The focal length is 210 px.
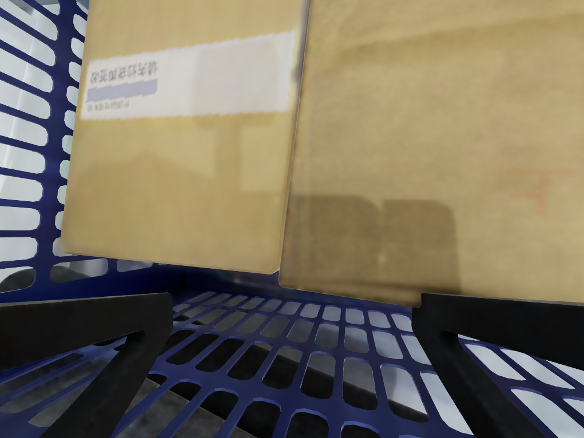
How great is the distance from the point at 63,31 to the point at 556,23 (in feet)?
0.95

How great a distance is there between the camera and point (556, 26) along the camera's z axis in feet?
0.22

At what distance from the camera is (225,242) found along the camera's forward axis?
11.2cm

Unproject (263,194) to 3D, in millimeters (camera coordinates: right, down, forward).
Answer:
(-14, -13, 108)

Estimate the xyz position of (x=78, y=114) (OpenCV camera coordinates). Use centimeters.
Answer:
(-15.1, -7.4, 14.9)

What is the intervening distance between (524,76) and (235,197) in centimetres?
12.0

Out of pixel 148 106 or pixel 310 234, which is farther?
pixel 148 106

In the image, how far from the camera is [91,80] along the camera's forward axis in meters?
0.15

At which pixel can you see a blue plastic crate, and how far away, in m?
(190, 284), 0.281 m

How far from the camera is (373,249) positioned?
77 millimetres

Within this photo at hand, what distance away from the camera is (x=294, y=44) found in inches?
4.26

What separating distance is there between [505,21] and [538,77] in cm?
2.3

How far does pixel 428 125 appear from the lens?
0.07 meters

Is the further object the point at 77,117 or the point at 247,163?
the point at 77,117

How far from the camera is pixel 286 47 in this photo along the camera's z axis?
0.11 m

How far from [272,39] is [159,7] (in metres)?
0.09

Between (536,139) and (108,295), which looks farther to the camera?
(108,295)

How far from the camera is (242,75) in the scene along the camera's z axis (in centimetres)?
11.5
